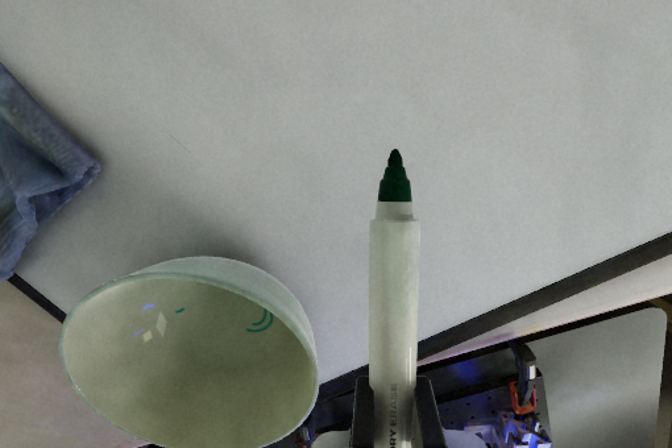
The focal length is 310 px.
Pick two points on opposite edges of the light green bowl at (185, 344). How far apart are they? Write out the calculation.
Physical size ≈ 14.9 cm
Opposite edges: (60, 355), (316, 355)
Apparent size = 316 − 60 = 256 px
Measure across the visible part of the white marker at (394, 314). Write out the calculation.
Physical size ≈ 1.7 cm
Opposite edges: (369, 314), (417, 314)
Apparent size = 417 − 369 = 48 px
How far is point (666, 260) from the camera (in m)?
0.273
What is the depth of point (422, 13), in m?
0.176
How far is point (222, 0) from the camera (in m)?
0.170
